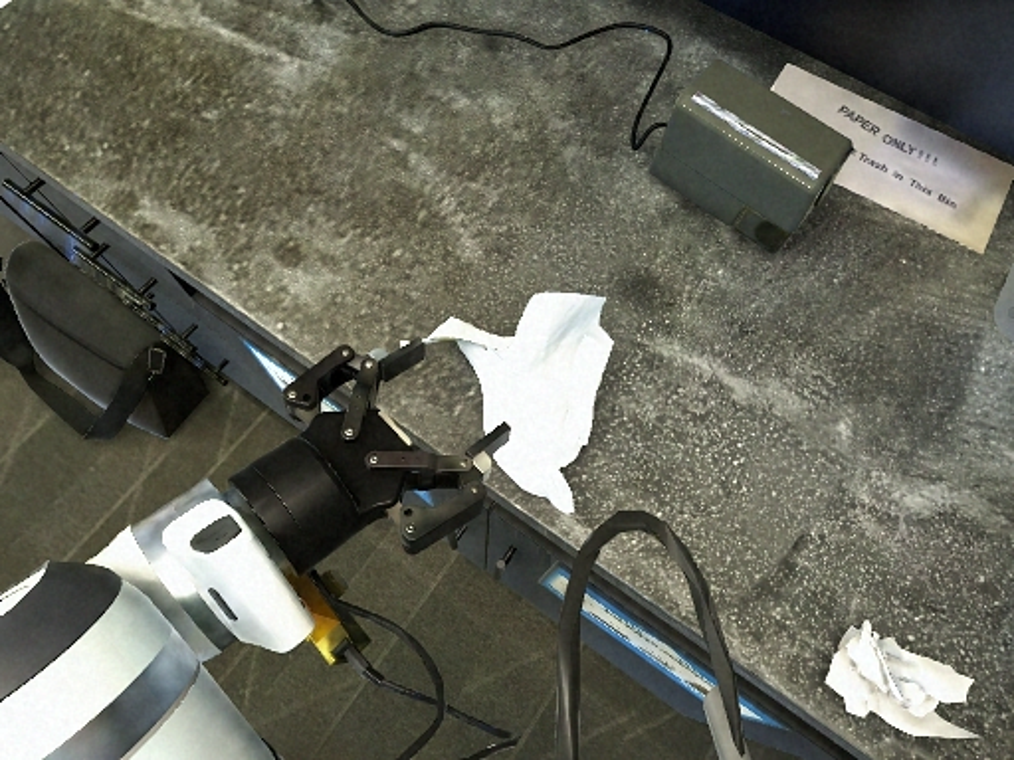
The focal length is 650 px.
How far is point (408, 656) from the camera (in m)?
1.289
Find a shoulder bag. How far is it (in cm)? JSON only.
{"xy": [52, 309], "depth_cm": 127.2}
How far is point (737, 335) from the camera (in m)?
0.614
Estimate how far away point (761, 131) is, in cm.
58.0
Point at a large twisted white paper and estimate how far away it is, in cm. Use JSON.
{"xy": [551, 398], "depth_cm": 53.8}
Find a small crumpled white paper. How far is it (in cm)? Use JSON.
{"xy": [866, 662], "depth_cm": 47.2}
